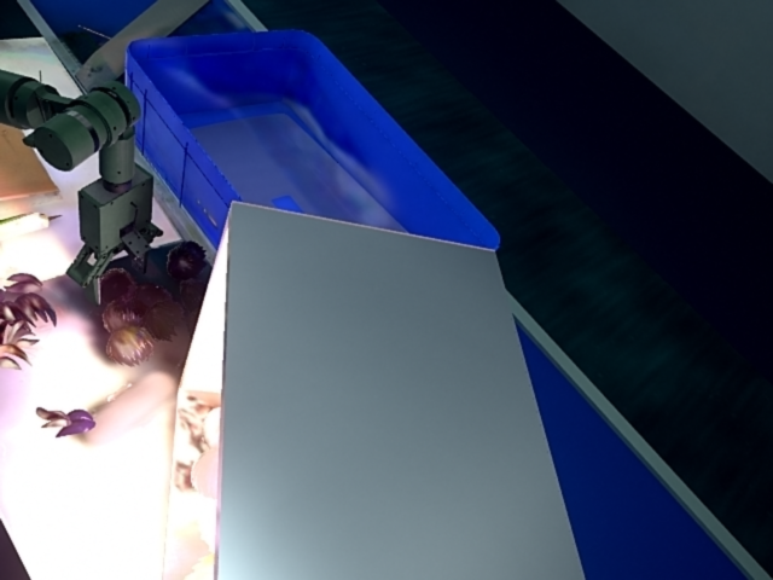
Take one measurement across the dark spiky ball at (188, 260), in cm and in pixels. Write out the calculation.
True span ≈ 5.4 cm
Endpoints: (168, 260), (202, 260)
Apparent span = 202 - 168 = 34 px
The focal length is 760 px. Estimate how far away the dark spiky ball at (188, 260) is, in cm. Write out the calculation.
Depth = focal length · true span / apparent span = 760 · 5.4 / 34 = 120.7 cm
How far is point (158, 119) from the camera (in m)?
1.31
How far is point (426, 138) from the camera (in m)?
1.78
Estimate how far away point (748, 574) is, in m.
1.27
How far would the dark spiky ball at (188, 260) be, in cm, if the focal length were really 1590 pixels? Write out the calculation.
Depth = focal length · true span / apparent span = 1590 · 5.4 / 34 = 252.5 cm
